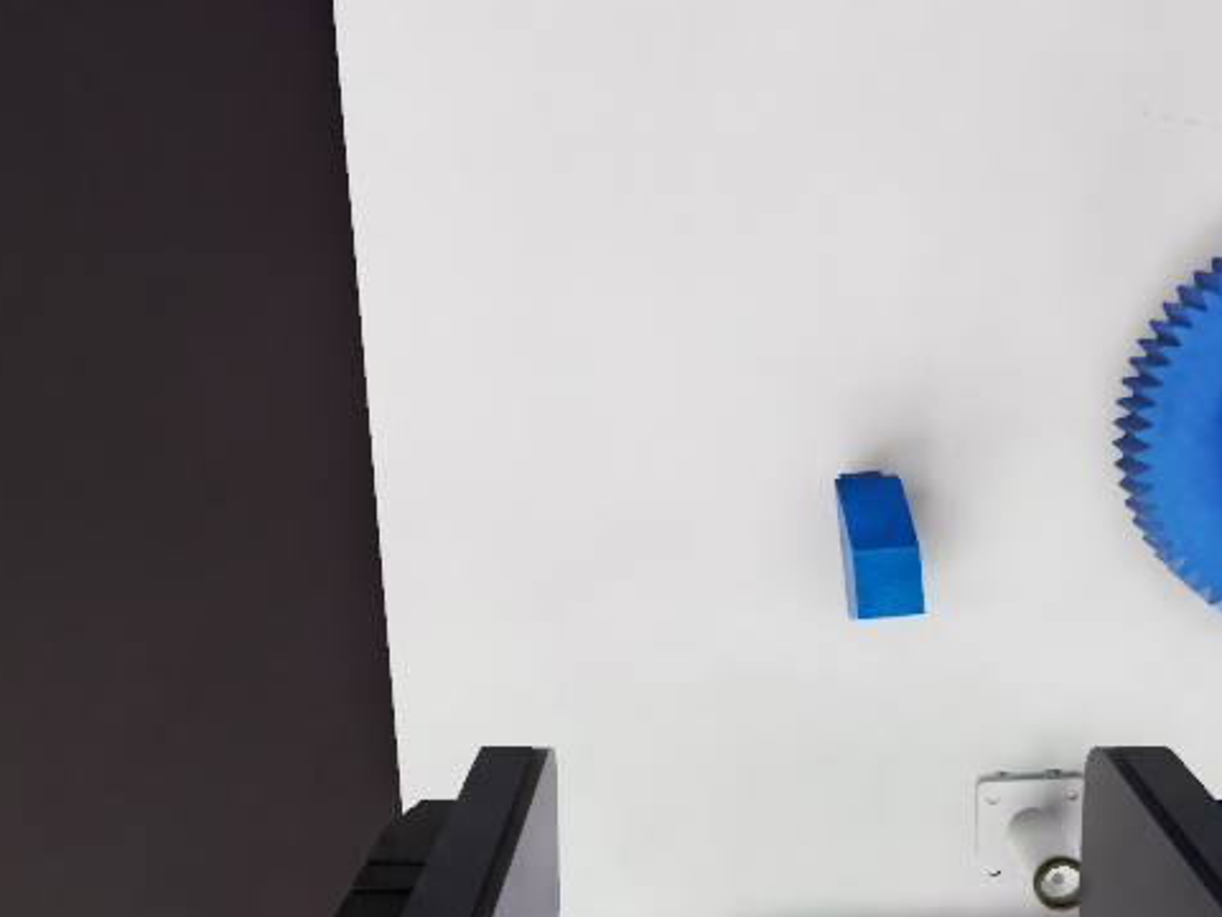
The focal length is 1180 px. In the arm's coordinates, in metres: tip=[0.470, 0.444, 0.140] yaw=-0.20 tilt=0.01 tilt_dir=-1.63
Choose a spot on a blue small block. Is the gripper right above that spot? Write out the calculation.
Blue small block: pixel (871, 589)
Spot straight below the gripper: (781, 605)
Offset right in the image ≈ 0.010 m
Offset up in the image ≈ 0.011 m
Image right, in the arm's axes = (cos(yaw), sin(yaw)) = (cos(-0.20), sin(-0.20)) = (0.980, -0.199)
Image up, in the arm's axes = (-sin(yaw), cos(yaw)) = (0.199, 0.980)
Move = offset right × image right + offset up × image up = 0.010 × (0.980, -0.199) + 0.011 × (0.199, 0.980) = (0.012, 0.009) m
Goal = tip + move = (0.470, 0.444) + (0.012, 0.009) = (0.482, 0.453) m
Distance to move = √(0.012² + 0.009²) = 0.015 m
Lined up (within 0.02 m)? 0.015 < 0.02, so yes
